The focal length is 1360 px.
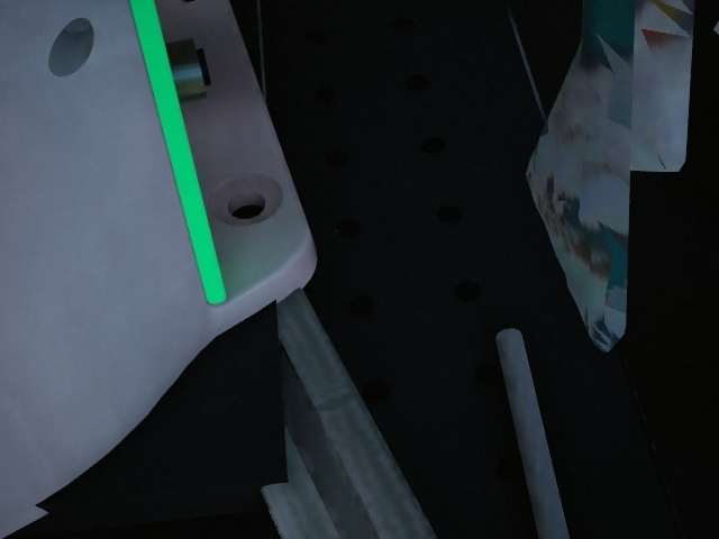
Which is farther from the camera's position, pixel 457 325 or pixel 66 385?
pixel 457 325

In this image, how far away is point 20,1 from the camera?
0.730ft

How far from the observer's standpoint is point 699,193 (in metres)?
0.359

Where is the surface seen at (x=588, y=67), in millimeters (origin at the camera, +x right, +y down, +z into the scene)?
(37, -33, 220)

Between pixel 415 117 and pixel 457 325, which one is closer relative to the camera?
pixel 457 325

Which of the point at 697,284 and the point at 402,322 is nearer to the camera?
the point at 402,322

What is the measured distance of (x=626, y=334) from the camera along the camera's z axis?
1.087 feet

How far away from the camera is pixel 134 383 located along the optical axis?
0.899 ft

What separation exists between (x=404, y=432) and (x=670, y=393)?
6.8 centimetres

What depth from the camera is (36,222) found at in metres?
0.240

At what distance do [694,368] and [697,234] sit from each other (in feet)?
0.140

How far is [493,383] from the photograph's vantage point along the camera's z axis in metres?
0.302

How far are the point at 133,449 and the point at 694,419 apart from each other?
12.9 centimetres

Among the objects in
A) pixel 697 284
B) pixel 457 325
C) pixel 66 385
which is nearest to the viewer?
pixel 66 385

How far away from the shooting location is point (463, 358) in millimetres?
307

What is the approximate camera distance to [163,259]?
10.56 inches

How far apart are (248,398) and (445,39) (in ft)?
0.467

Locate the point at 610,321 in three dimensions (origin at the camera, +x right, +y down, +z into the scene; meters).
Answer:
(0.046, 0.010, 0.252)

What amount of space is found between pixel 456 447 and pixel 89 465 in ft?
0.254

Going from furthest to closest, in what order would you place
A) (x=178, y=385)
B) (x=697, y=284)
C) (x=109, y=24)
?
(x=697, y=284)
(x=178, y=385)
(x=109, y=24)

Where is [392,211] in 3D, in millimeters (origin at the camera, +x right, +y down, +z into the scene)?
(8, -14, 339)

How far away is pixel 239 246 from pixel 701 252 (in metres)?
0.122

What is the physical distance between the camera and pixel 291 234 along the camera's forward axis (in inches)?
11.82
